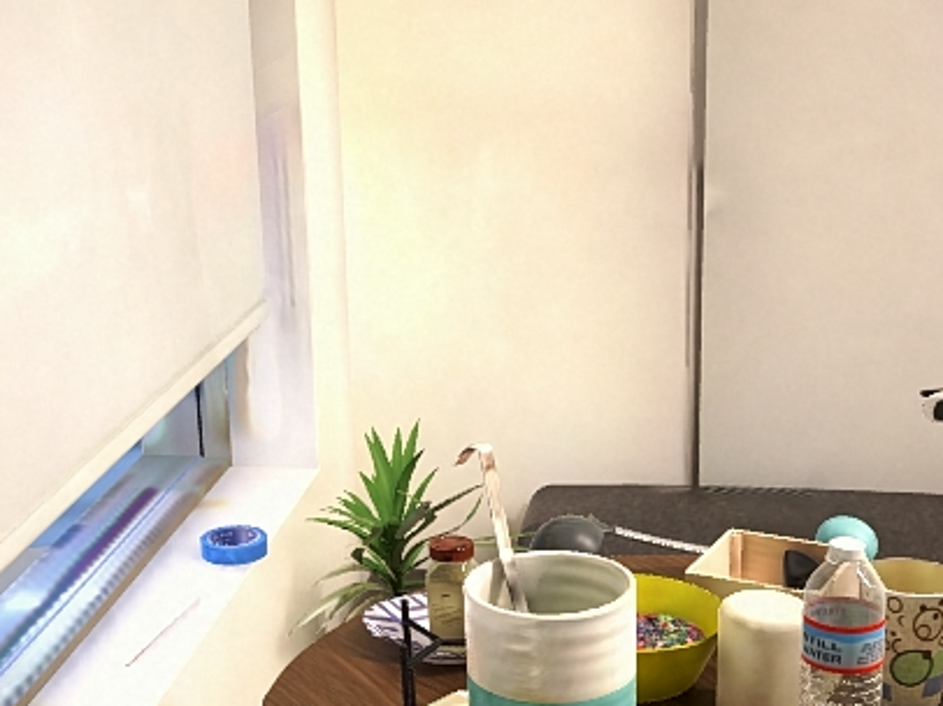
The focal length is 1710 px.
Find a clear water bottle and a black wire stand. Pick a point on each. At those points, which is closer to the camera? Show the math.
Clear water bottle: pixel (848, 639), depth ≈ 133.3 cm
Black wire stand: pixel (407, 621), depth ≈ 149.3 cm
Comparison: 133.3 < 149.3
Answer: clear water bottle
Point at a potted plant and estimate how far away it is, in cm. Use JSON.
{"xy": [379, 488], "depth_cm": 269.3}
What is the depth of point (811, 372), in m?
2.813
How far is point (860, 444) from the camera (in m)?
2.829
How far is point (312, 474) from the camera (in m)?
2.764
